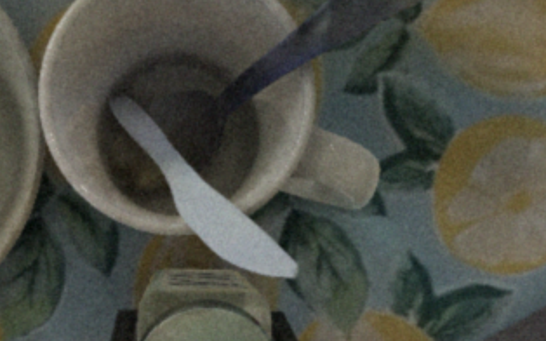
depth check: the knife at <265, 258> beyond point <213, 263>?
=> No.
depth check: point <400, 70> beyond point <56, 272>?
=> Yes.
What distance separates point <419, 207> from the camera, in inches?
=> Roughly 11.1 in.
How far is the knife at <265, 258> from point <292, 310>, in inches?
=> Roughly 5.3 in.
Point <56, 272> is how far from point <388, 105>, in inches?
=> Roughly 6.9 in.
